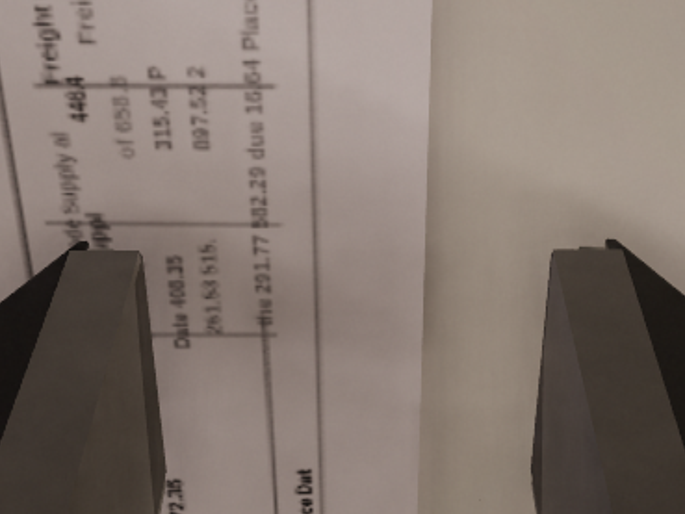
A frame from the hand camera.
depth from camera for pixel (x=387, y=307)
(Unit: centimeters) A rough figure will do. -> 14 centimeters
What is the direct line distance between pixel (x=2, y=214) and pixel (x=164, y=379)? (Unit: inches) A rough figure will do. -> 1 inch
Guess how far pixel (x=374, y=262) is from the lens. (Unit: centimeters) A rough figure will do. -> 14 centimeters
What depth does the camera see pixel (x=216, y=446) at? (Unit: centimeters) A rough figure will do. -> 15 centimeters
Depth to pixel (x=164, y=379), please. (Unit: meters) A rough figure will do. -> 0.14 meters
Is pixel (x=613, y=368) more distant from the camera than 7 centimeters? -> Yep
